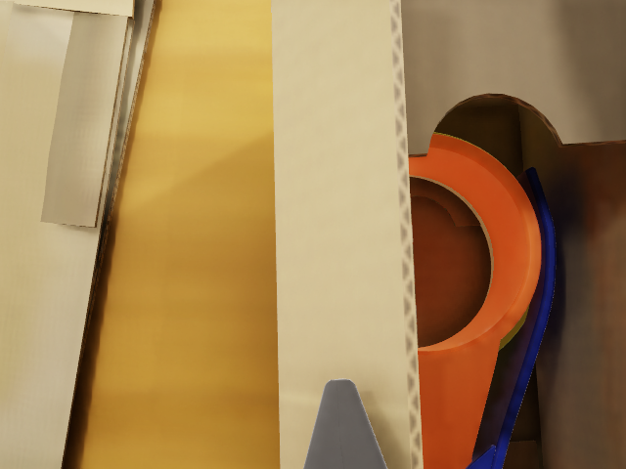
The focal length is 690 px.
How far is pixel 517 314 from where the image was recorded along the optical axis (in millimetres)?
231

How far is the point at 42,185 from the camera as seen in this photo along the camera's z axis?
0.288 m

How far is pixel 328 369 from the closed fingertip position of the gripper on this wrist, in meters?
0.016

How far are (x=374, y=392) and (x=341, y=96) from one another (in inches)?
2.35

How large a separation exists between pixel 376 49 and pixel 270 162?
175 mm

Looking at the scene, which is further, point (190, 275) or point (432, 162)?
point (190, 275)

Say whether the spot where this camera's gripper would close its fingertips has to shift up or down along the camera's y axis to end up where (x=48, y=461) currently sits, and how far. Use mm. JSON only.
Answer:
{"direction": "down", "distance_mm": 60}

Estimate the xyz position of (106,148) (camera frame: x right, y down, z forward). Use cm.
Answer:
(-8.7, -3.6, 29.0)

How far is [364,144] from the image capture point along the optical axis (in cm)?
13.4

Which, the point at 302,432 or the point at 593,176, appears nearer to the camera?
the point at 302,432

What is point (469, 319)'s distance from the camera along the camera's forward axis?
0.289m

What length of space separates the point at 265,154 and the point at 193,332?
8.3 cm

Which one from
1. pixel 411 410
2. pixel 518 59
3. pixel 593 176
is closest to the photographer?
pixel 411 410

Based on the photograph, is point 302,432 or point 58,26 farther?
point 58,26

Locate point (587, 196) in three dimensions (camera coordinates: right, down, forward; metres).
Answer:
(0.091, -0.013, 0.229)

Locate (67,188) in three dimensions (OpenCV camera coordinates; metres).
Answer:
(-0.103, -0.019, 0.288)

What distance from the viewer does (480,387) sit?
0.228 m

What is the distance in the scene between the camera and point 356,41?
13.8cm

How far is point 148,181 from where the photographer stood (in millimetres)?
302

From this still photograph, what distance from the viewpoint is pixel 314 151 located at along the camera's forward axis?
151mm

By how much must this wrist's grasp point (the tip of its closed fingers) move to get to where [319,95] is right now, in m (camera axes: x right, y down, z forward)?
(-0.003, -0.060, 0.024)

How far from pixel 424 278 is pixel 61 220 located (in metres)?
0.153

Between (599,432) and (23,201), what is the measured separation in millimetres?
235

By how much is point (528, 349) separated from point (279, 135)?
11.7 centimetres

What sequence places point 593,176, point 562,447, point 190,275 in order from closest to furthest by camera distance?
1. point 593,176
2. point 562,447
3. point 190,275

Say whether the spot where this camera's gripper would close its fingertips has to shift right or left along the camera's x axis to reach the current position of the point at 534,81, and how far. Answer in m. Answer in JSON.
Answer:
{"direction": "right", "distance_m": 0.050}

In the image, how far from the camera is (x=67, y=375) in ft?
0.912
